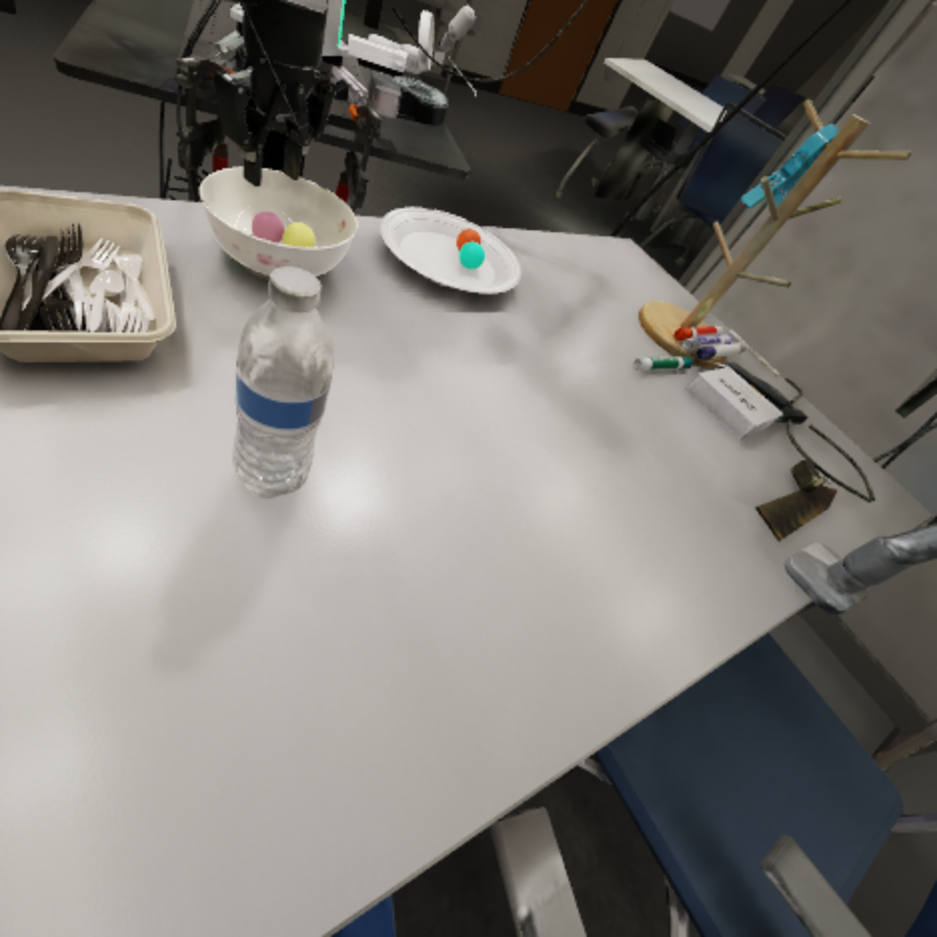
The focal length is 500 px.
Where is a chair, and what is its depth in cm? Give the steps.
Location: (541, 885)
Endpoints: (505, 888), (564, 870)
Size in the image = √((564 - 505)² + (888 - 870)²) = 62 px
True size ≈ 4.7 cm
Depth = focal length · true size / size in the image = 500 · 4.7 / 62 = 37.9 cm
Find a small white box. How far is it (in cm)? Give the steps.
Location: (715, 387)
Endpoints: (701, 372), (764, 429)
Size in the image = √((764 - 701)² + (429 - 372)²) = 85 px
True size ≈ 12.4 cm
Depth = focal length · true size / size in the image = 500 · 12.4 / 85 = 72.9 cm
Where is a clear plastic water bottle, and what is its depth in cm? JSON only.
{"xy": [263, 457], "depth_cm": 37.4}
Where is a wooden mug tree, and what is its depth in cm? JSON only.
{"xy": [653, 315], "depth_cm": 87.1}
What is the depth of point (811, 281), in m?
1.315
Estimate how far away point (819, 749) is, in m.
0.795
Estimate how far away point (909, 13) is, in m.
1.070
